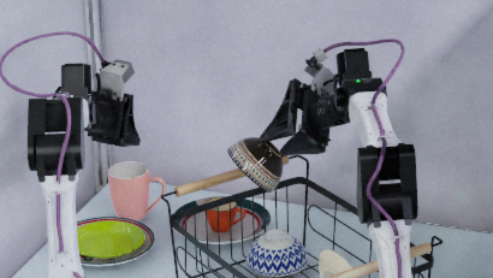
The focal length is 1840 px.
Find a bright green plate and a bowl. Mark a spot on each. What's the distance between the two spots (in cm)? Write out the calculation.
Bright green plate: pixel (91, 242), depth ≈ 363.8 cm
Bowl: pixel (249, 153), depth ≈ 330.1 cm
Offset across the image ≈ 34.0 cm
Depth offset = 363.8 - 330.1 = 33.7 cm
Total distance = sqrt(offset across the image^2 + depth offset^2) = sqrt(34.0^2 + 33.7^2) = 47.9 cm
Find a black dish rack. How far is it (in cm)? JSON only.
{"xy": [201, 185], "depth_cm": 342.8}
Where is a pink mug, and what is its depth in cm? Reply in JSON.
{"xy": [124, 185], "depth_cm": 368.4}
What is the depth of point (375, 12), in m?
3.560
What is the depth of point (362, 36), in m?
3.594
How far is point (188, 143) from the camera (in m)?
3.859
